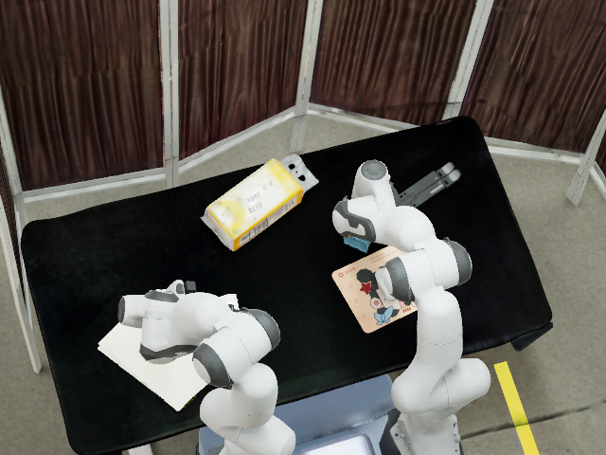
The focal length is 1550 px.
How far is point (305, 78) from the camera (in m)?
4.99
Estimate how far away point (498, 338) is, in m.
4.36
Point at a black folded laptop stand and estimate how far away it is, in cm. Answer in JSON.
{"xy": [425, 192], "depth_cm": 451.9}
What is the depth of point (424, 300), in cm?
373.3
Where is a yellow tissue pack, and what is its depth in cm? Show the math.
Pixel: (254, 211)
Edges: (215, 233), (305, 165)
Span in the image = sqrt((305 - 215)^2 + (233 - 165)^2) = 113 px
True span: about 33.7 cm
Distance = focal length * true span / span in the image = 1550 * 33.7 / 113 = 462.3 cm
